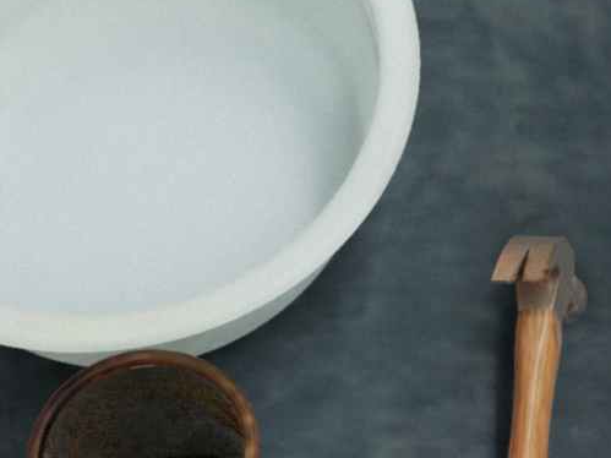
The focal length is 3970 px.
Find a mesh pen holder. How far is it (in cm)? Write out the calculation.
Position in the image: (245, 414)
Edges: (46, 403), (249, 403)
Size in pixels = 249 − 46 = 203 px
True size ≈ 8.5 cm
Distance = focal length × true size ÷ size in pixels = 3970 × 8.5 ÷ 203 = 166.2 cm
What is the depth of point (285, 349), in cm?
175.8
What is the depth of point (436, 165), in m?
1.800
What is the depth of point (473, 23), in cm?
183.8
